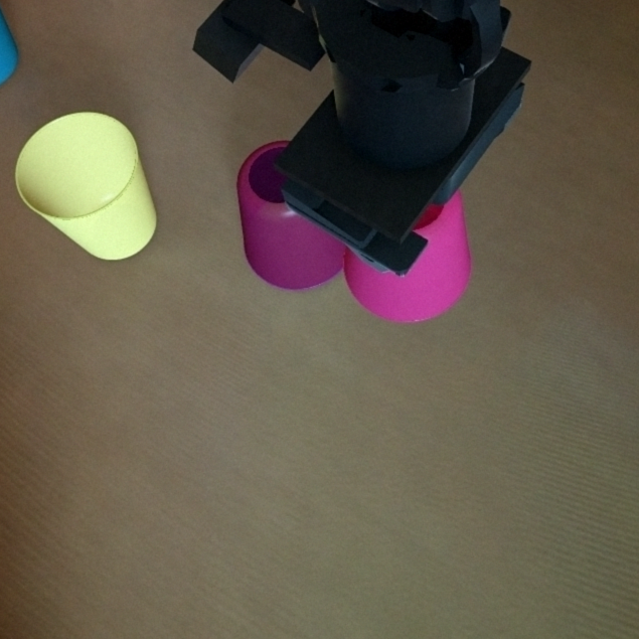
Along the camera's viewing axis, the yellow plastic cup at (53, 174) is 0.562 meters out.
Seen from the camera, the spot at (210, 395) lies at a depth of 0.546 meters.
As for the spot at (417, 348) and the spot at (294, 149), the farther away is the spot at (417, 348).
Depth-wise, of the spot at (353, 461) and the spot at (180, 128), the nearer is the spot at (353, 461).
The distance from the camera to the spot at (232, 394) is 0.545 meters.
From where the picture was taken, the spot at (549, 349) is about 0.533 meters away.
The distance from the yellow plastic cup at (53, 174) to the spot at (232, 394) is 0.189 meters.
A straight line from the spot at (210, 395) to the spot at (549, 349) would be 0.218 meters long.
